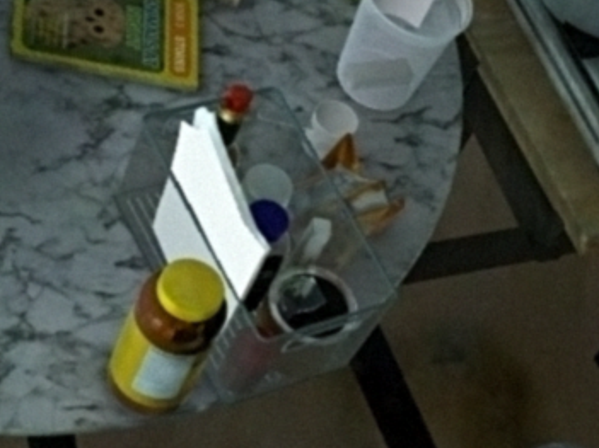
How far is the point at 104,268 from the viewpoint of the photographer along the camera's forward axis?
165.2 centimetres

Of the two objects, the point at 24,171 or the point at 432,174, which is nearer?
the point at 24,171

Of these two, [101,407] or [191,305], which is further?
[101,407]

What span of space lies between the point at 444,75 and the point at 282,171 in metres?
0.35

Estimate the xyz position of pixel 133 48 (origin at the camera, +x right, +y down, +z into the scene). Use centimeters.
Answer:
(-16.9, -17.9, 180.9)

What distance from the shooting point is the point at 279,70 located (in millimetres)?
1866

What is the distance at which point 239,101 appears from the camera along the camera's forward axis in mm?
1579

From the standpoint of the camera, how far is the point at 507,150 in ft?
6.60

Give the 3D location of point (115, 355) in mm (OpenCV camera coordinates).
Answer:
(-162, 115, 1549)

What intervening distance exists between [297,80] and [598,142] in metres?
0.35

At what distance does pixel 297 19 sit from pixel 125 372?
1.778 ft

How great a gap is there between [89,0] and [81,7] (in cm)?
1.4

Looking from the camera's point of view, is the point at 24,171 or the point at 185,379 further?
the point at 24,171

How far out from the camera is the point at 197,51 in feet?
6.01

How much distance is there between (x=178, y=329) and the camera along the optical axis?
1.47 m

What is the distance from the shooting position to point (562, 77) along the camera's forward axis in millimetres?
2006

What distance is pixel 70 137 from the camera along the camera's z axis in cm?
172.9
